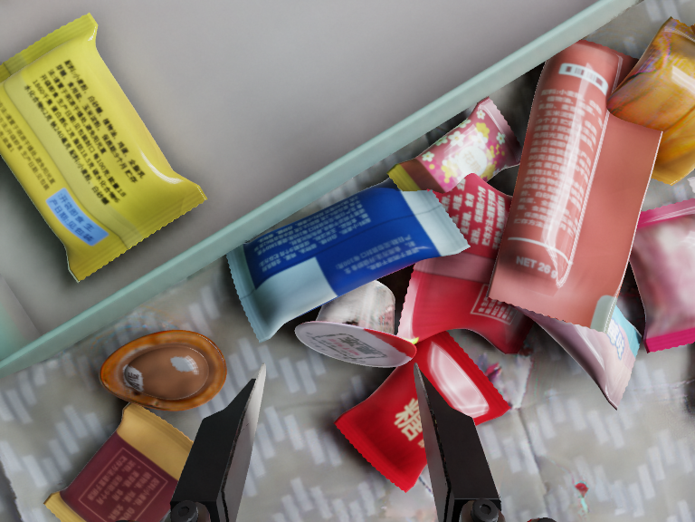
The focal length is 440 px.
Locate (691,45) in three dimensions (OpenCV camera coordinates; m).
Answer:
(0.134, -0.084, 0.172)

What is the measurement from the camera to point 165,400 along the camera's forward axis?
0.601ft

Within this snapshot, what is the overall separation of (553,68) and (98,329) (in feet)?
0.70

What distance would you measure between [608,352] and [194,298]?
0.17m

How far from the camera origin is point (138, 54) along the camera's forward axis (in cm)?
17.8

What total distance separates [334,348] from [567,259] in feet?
0.31

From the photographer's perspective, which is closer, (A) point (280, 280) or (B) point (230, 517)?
(B) point (230, 517)

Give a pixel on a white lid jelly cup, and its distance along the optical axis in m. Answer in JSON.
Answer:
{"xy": [347, 323], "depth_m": 0.158}

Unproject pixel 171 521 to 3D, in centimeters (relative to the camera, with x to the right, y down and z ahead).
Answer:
(-3.8, 5.6, 9.5)

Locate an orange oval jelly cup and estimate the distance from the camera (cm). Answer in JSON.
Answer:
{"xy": [158, 364], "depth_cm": 17.3}

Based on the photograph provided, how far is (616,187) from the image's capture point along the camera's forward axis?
16.6 centimetres

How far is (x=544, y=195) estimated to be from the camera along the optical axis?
0.522 ft

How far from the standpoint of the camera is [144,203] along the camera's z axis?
0.554 ft

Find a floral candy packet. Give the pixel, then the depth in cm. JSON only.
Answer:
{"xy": [480, 131], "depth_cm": 17.5}

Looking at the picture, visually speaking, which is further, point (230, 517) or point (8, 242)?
point (8, 242)

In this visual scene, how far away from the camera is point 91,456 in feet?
0.63

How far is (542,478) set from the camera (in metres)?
0.19

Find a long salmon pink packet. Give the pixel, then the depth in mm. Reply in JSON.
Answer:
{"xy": [570, 278], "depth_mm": 158}

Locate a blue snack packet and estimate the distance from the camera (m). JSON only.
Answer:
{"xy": [277, 265], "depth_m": 0.166}

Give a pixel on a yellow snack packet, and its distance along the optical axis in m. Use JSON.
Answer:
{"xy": [93, 168], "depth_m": 0.163}

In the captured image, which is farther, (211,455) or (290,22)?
(290,22)

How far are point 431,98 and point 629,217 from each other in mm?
87

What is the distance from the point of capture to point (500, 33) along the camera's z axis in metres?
0.18
